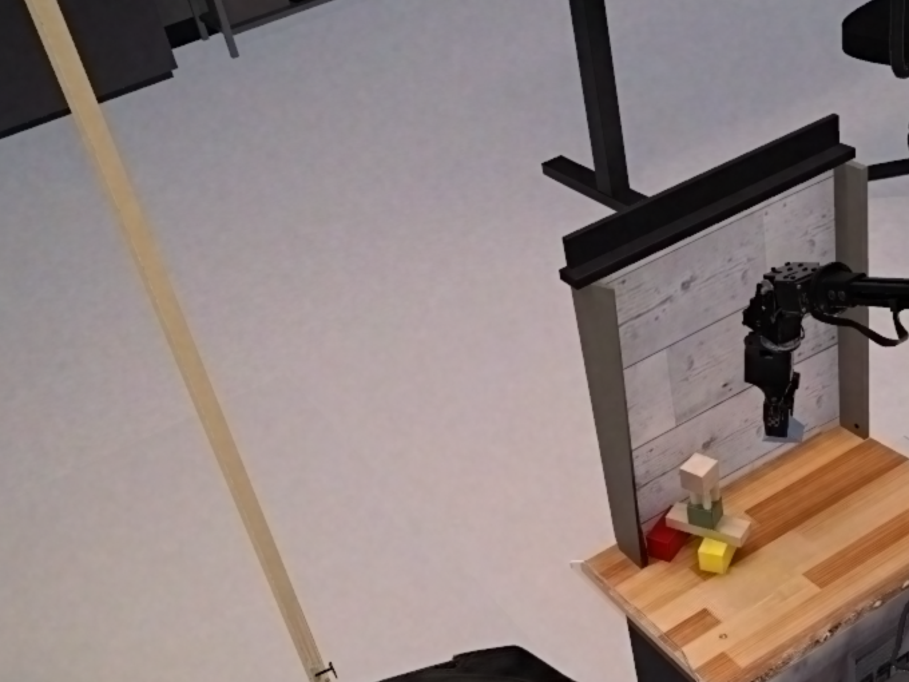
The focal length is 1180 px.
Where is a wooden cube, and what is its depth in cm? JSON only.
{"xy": [694, 476], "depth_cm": 123.5}
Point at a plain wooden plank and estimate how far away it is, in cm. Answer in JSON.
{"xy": [678, 518], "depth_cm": 130.3}
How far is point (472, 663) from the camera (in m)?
1.232
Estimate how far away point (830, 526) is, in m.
1.315
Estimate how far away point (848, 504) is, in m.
1.337
